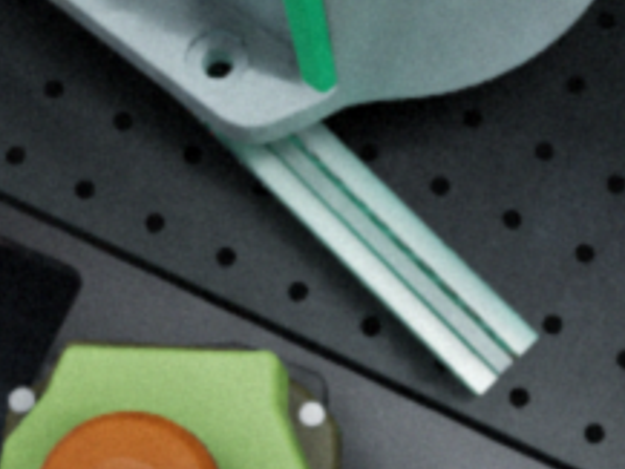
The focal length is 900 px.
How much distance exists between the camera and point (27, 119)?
0.995ft

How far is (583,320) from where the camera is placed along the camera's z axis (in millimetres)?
273

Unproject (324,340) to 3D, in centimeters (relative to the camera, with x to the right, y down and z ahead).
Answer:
(0.4, 3.3, 27.6)

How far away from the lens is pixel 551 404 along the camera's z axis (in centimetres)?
26.6

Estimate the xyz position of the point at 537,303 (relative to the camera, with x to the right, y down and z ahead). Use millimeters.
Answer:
(70, 22, 276)

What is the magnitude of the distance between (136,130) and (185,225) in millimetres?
36

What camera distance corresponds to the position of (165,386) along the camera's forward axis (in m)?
0.23

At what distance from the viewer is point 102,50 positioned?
0.31 m

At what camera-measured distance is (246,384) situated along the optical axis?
0.23 m

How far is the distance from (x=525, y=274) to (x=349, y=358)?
0.06 metres

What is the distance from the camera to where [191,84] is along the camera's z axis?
248 millimetres

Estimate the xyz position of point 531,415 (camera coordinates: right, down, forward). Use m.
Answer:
(0.067, 0.055, 0.266)

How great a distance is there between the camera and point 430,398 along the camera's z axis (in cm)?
26.9

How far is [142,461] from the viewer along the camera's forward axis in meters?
0.19

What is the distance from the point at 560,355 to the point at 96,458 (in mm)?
146
